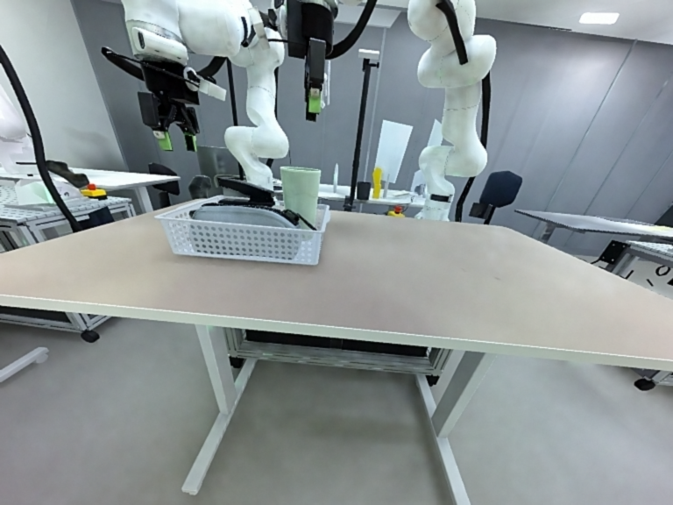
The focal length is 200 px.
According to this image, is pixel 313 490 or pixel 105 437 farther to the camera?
pixel 105 437

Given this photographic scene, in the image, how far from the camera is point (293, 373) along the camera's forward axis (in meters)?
1.101

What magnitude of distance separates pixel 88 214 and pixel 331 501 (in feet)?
5.625

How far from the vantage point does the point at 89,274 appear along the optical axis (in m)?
0.308

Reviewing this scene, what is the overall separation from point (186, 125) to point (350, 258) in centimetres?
52.9

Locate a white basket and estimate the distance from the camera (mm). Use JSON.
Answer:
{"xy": [307, 252], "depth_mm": 370}

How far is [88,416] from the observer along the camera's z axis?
0.860 metres

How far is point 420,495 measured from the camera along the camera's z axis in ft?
2.411

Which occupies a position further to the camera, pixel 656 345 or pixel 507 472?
pixel 507 472

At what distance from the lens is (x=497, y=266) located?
454 millimetres

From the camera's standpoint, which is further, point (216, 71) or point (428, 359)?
point (428, 359)

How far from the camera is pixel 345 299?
30.6 centimetres

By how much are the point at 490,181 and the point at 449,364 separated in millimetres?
1353

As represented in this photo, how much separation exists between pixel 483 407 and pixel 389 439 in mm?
537

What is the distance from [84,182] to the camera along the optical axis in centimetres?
105.5

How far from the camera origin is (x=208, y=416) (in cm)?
89.8

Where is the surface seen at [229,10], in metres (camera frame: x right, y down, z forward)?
(-0.235, -0.531, 0.444)

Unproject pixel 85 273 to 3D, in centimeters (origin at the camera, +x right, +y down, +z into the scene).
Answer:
(-38.3, 3.3, 30.9)
